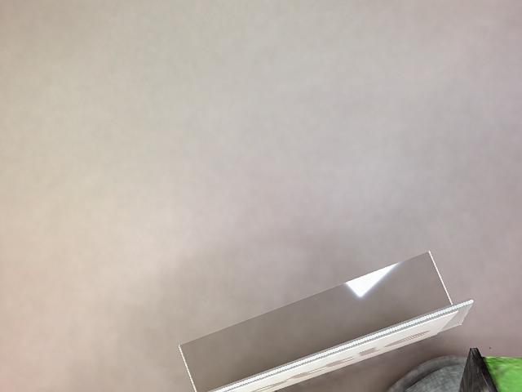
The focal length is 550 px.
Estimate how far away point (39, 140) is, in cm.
27.5
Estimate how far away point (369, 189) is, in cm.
24.2
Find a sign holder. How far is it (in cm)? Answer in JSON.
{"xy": [239, 349], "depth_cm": 24.9}
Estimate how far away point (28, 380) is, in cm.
27.0
